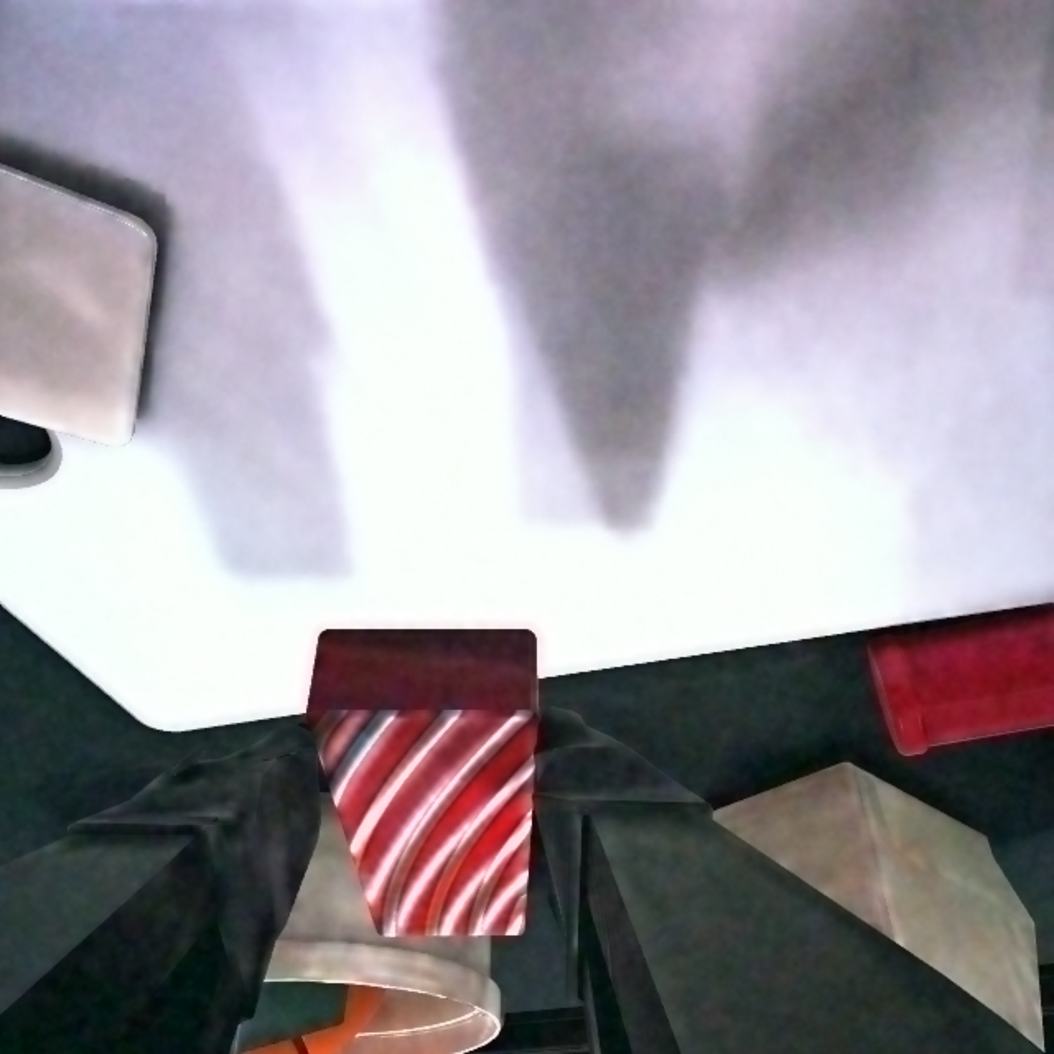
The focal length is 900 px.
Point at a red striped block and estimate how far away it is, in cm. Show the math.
Pixel: (419, 763)
Edges: (328, 783), (533, 783)
Size in pixels = 533 - 328 = 205 px
Physical size ~ 2.4 cm
Depth = focal length * physical size / size in pixels = 900 * 2.4 / 205 = 10.5 cm
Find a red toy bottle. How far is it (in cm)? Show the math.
Pixel: (979, 694)
Edges: (959, 624), (981, 737)
Size in pixels = sqrt((981 - 959)**2 + (737 - 624)**2) = 115 px
Physical size ~ 2.6 cm
Depth = focal length * physical size / size in pixels = 900 * 2.6 / 115 = 20.3 cm
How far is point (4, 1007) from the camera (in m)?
0.054
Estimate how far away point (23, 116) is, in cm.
11.8
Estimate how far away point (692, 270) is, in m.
0.137
